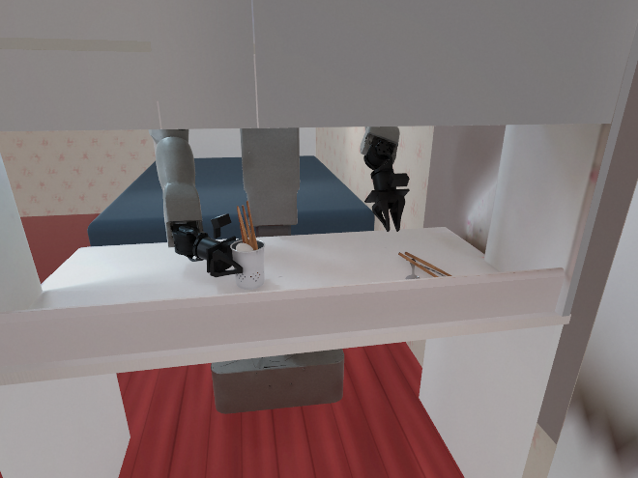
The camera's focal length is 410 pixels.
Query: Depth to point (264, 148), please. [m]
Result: 1.31 meters
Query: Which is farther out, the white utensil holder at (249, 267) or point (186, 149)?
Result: point (186, 149)
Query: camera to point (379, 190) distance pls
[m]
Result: 1.04 meters
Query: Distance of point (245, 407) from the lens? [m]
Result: 1.52 meters
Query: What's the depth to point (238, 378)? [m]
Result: 1.47 meters
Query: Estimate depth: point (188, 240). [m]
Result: 1.06 meters
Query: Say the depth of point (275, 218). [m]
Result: 1.40 meters
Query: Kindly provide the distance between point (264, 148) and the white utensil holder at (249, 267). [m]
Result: 0.49 meters
